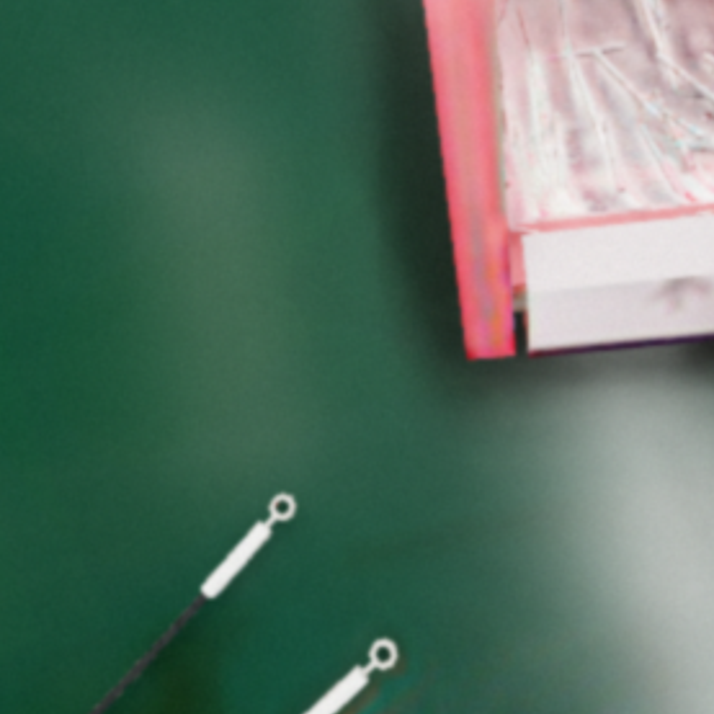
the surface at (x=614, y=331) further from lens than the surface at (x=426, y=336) no
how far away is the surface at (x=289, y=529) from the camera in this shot about 0.138 m
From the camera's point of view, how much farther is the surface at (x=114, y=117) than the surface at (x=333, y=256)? about 0.027 m
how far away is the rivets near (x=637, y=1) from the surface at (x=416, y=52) about 0.057 m
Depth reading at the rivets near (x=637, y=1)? about 0.147 m
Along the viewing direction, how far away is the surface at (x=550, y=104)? about 0.145 m
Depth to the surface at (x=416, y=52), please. about 0.164 m
